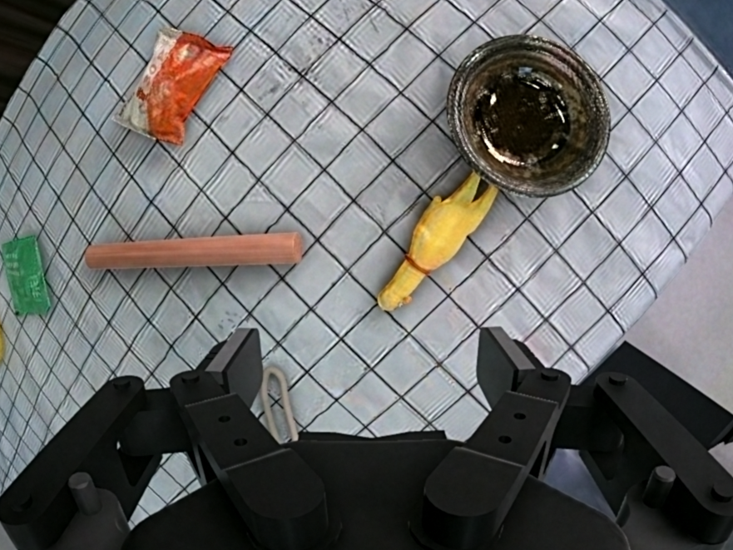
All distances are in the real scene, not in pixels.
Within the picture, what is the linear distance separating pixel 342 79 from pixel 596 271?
0.920 feet

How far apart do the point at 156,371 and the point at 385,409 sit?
9.72 inches

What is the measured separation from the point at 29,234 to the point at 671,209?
0.713 meters

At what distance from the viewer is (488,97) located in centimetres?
32.7

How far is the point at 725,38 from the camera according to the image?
27.8cm

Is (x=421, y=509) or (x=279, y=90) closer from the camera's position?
(x=421, y=509)

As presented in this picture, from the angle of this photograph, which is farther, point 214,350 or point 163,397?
point 214,350

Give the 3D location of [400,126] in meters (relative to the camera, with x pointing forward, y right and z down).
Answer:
(0.346, 0.029, -0.126)

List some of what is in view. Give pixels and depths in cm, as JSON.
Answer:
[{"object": "green packet", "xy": [19, 280], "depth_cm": 41.2}, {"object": "bowl", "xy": [524, 117], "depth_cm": 32.8}, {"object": "crumpled wrapper", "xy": [148, 114], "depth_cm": 34.5}, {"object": "yellow rubber chicken toy", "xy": [430, 235], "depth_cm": 32.4}, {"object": "rope", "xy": [281, 376], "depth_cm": 38.5}, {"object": "wooden stick", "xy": [111, 255], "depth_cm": 37.4}]

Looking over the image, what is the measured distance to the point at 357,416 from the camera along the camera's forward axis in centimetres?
38.7

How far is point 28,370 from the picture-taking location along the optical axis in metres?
0.453

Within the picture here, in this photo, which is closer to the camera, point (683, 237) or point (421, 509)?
point (421, 509)

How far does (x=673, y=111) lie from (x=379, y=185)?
0.950ft

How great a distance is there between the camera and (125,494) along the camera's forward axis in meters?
0.080

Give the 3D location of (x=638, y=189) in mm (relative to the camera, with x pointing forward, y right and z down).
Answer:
(321, 242, -76)

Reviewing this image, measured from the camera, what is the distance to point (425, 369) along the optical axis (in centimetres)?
37.0

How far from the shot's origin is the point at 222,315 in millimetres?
392

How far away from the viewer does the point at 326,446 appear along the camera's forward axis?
0.080 m
